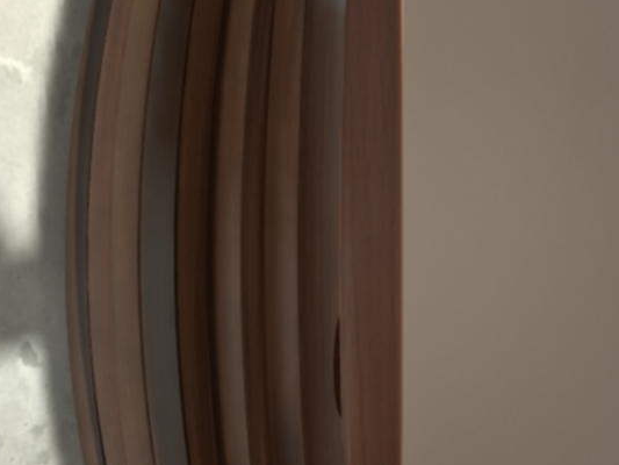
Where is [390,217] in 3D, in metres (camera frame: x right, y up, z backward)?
(0.018, 0.003, -0.109)

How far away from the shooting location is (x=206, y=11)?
0.169 m

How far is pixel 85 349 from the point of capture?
0.197 meters

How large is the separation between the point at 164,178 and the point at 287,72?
0.070 metres

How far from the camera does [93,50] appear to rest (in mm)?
199

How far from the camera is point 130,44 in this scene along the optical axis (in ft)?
0.622

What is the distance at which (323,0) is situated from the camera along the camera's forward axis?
0.722 feet

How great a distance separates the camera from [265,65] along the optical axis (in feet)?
0.632

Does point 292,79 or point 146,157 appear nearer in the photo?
point 146,157

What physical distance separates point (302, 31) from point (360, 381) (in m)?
0.144

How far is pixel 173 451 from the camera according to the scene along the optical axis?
6.31 inches

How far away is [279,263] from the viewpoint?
194 mm

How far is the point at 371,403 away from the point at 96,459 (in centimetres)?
15.6

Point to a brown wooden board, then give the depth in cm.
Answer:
(229,163), 17.7 cm

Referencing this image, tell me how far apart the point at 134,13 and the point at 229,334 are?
0.137m

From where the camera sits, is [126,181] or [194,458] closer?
[194,458]

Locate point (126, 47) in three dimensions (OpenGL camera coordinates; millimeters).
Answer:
(-82, 76, -193)

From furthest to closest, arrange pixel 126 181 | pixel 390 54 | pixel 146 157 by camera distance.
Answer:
1. pixel 126 181
2. pixel 146 157
3. pixel 390 54
